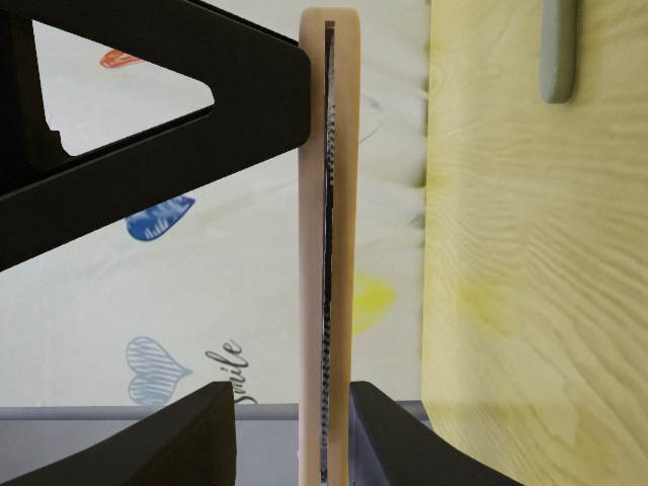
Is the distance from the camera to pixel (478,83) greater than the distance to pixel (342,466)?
Yes.
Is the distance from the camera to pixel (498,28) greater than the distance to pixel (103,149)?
Yes.
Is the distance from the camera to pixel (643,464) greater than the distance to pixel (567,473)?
No.
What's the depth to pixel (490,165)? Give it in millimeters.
425 mm.
